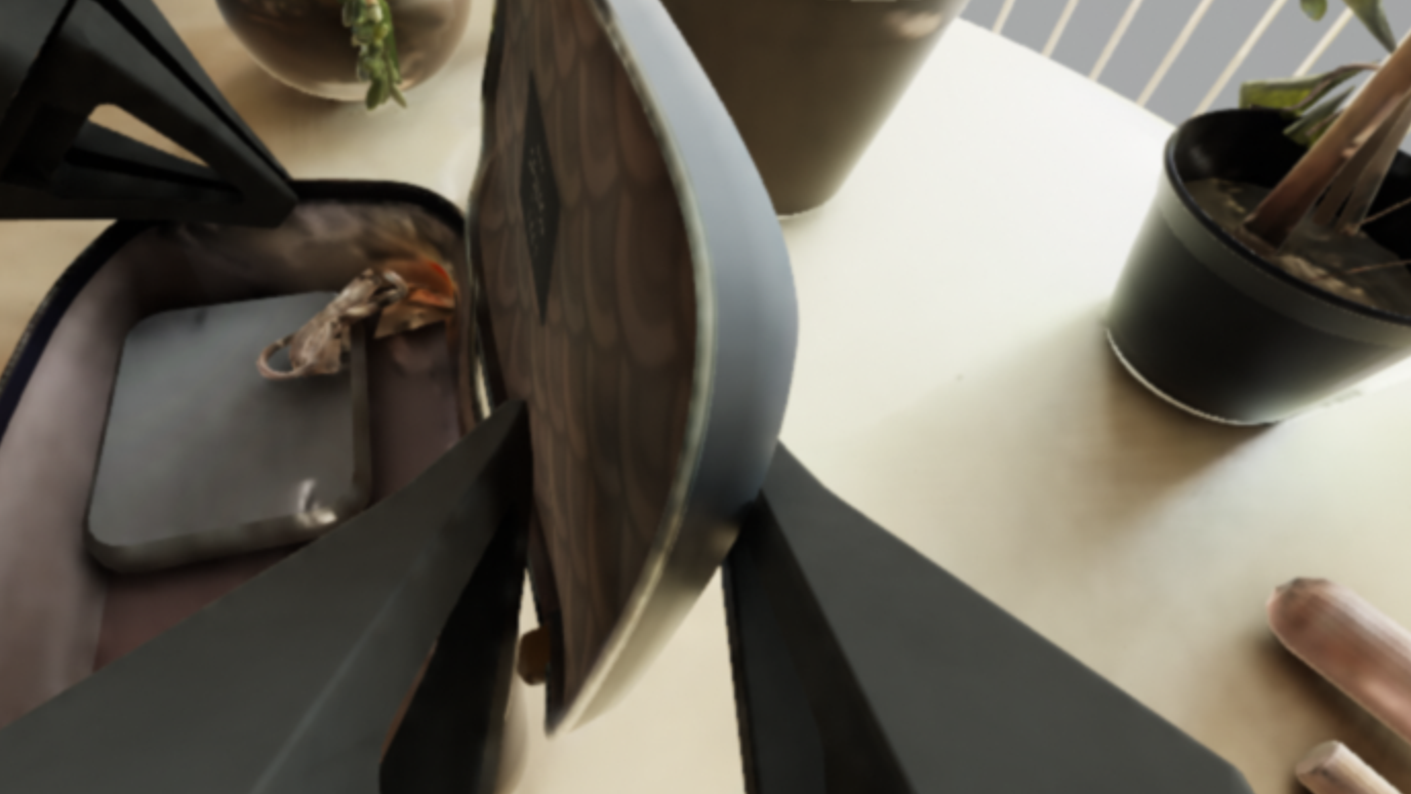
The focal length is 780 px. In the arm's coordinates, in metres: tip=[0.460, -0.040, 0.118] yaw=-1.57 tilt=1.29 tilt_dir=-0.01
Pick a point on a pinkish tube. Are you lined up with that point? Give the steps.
Pinkish tube: at (1344, 653)
Where the gripper would land if lowered straight down: (615, 527)
Error right in the image ≈ 0.199 m
Error up in the image ≈ 0.008 m (measured in the arm's xy plane; from this camera angle, the point appears below the landing spot)
Image right, in the arm's axes = (cos(yaw), sin(yaw)) = (cos(-1.57), sin(-1.57)) = (0.001, -1.000)
Image up, in the arm's axes = (-sin(yaw), cos(yaw)) = (1.000, 0.001)
Move = error right × image right + error up × image up = 0.199 × (0.001, -1.000) + 0.008 × (1.000, 0.001) = (0.008, -0.199) m
New position = tip + move = (0.460, -0.040) + (0.008, -0.199) = (0.468, -0.239) m
Distance to move = √(0.008² + (-0.199)²) = 0.199 m
Lined up (within 0.02 m)? 0.199 ≥ 0.02, so no
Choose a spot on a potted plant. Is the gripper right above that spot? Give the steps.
Potted plant: at (1237, 273)
Where the gripper would land if lowered straight down: (615, 527)
Error right in the image ≈ 0.185 m
Error up in the image ≈ 0.104 m
Image right, in the arm's axes = (cos(yaw), sin(yaw)) = (cos(-1.57), sin(-1.57)) = (0.001, -1.000)
Image up, in the arm's axes = (-sin(yaw), cos(yaw)) = (1.000, 0.001)
Move = error right × image right + error up × image up = 0.185 × (0.001, -1.000) + 0.104 × (1.000, 0.001) = (0.104, -0.185) m
New position = tip + move = (0.460, -0.040) + (0.104, -0.185) = (0.564, -0.225) m
Distance to move = √(0.104² + (-0.185)²) = 0.212 m
Lined up (within 0.02 m)? 0.212 ≥ 0.02, so no
